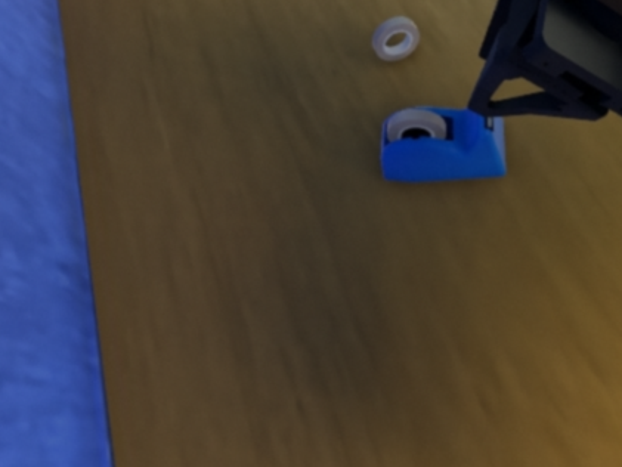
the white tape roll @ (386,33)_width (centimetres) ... 4.3
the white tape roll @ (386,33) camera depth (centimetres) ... 49.4
